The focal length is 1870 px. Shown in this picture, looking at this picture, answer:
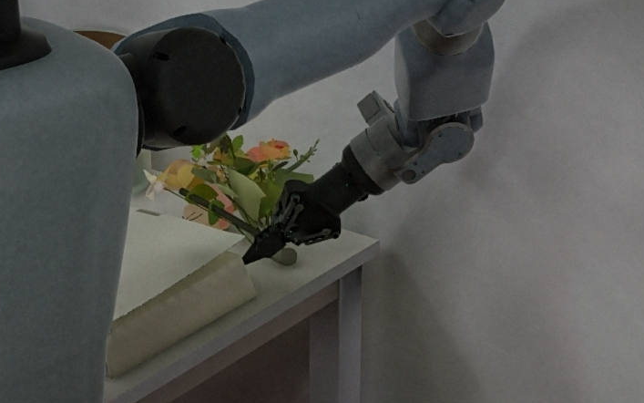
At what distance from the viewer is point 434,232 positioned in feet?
7.743

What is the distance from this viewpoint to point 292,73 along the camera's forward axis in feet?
5.425

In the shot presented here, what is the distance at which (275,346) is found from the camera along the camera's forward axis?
2596mm

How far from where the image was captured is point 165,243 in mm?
2202

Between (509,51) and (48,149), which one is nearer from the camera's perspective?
(48,149)

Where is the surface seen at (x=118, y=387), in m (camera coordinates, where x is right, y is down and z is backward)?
(-0.223, 0.203, -2.053)

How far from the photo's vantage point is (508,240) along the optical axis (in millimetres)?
2295

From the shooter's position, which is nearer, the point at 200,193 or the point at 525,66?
the point at 525,66

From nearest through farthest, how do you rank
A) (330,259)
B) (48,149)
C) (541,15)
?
(48,149) < (541,15) < (330,259)

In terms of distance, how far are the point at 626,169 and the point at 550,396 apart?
33.8 cm

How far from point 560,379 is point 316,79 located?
2.531 feet

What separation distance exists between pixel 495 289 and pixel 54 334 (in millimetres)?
951

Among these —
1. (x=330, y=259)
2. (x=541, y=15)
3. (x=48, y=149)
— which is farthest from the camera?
(x=330, y=259)

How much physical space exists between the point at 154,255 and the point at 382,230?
0.361 m

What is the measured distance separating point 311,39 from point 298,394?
1.028 metres

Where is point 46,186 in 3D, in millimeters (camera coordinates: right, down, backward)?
(-210, -11, -1424)

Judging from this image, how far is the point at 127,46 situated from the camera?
160.4cm

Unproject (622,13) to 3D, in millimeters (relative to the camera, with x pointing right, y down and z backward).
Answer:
(337, -211, -2095)

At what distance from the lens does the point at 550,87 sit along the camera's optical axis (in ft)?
7.167

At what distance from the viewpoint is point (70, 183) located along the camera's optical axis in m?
1.439

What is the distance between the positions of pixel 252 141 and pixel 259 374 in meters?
0.352

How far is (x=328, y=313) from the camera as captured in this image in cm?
241.9
